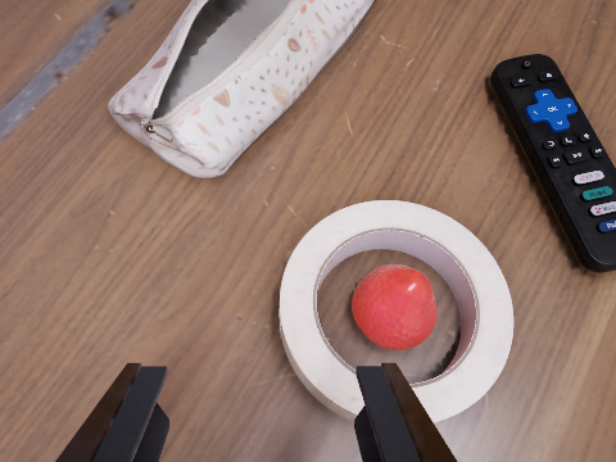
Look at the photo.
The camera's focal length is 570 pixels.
Compare the depth of the red strawberry seen at (381, 313) and the white pencil case seen at (220, 82); which is closer to the camera?
the red strawberry
From the camera, how far is the cream tape roll seen at (467, 263)?
0.292 m
Estimate depth: the surface at (149, 433).
0.154 m
